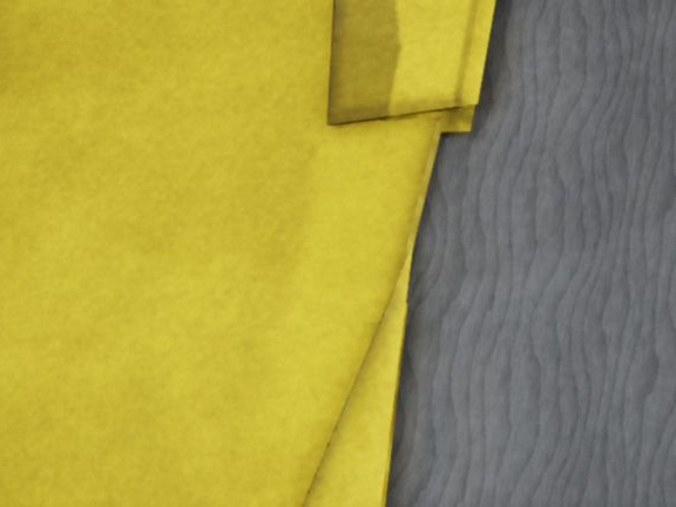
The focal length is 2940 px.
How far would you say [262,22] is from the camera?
2.984ft

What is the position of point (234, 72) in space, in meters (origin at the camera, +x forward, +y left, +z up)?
(0.899, 0.032, 0.055)

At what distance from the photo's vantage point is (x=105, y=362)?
2.744ft

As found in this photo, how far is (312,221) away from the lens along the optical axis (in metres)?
0.852

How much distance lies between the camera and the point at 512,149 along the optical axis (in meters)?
0.858

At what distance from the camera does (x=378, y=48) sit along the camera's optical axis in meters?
0.884

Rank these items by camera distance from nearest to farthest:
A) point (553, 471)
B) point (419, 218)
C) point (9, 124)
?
1. point (553, 471)
2. point (419, 218)
3. point (9, 124)

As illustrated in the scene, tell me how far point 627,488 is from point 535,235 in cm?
9.4

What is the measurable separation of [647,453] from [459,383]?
2.34 inches

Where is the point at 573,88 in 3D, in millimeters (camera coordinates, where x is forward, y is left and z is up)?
(868, -69, 49)

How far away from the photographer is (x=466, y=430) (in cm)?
79.7

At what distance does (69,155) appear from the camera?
893 millimetres

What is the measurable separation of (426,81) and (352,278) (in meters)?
0.072

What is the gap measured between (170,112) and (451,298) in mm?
120

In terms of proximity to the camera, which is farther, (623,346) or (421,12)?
(421,12)

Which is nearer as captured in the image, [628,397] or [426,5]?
[628,397]

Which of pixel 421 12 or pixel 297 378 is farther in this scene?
pixel 421 12

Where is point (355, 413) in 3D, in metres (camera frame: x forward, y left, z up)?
(0.798, -0.005, -0.044)

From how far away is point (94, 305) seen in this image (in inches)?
33.51

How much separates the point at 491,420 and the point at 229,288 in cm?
9.3

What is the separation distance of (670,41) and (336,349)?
143 millimetres

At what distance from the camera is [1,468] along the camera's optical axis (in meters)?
0.820

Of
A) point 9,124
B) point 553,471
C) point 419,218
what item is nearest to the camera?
point 553,471
